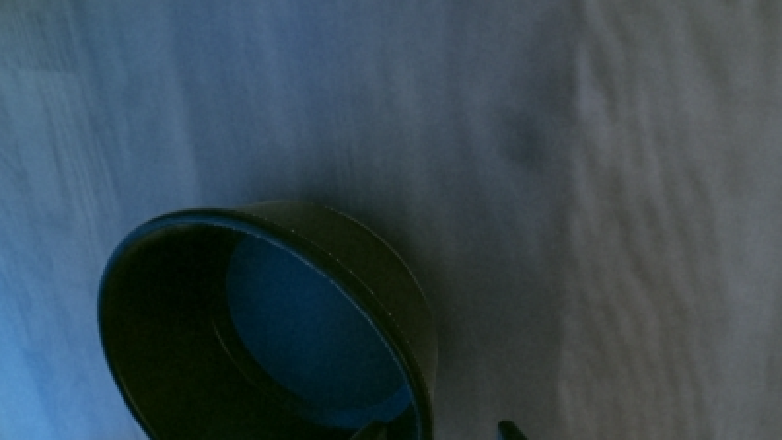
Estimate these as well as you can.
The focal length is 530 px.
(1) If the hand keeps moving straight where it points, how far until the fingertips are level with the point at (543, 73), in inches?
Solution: 0.2 in
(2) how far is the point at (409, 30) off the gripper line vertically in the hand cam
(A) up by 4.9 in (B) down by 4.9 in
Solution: (A) up by 4.9 in
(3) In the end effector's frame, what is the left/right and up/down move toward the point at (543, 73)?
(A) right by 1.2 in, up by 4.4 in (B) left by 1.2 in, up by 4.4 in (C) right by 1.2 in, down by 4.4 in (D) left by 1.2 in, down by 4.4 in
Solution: (A) right by 1.2 in, up by 4.4 in
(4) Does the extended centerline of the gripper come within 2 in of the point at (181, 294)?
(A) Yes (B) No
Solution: (B) No
